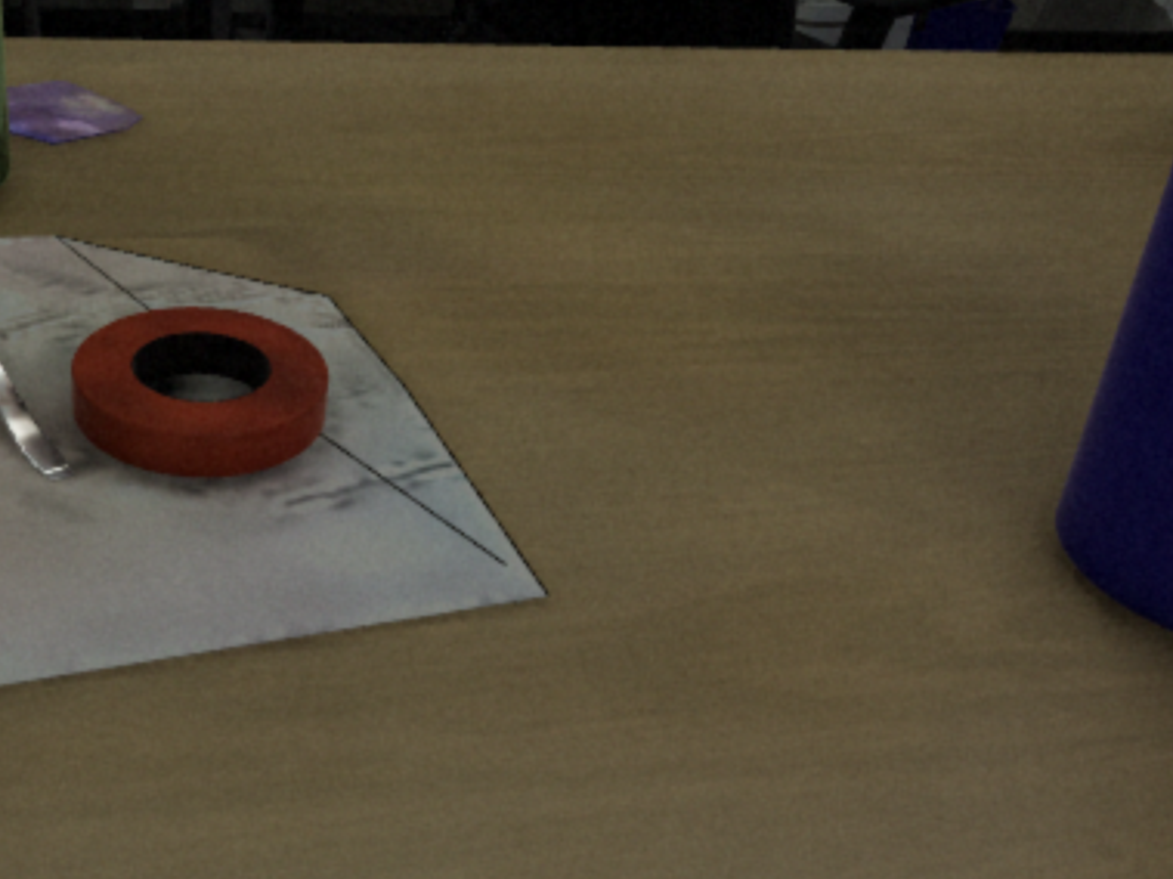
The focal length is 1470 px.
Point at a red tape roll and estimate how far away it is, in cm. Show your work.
Position in the image: (112, 366)
Opposite edges: (71, 391), (327, 391)
Apparent span = 327 - 71 = 256 px
Physical span: about 8.9 cm
Distance = focal length * physical span / apparent span = 1470 * 8.9 / 256 = 51.1 cm
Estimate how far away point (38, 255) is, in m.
0.627
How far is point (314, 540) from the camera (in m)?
0.481
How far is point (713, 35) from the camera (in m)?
1.729
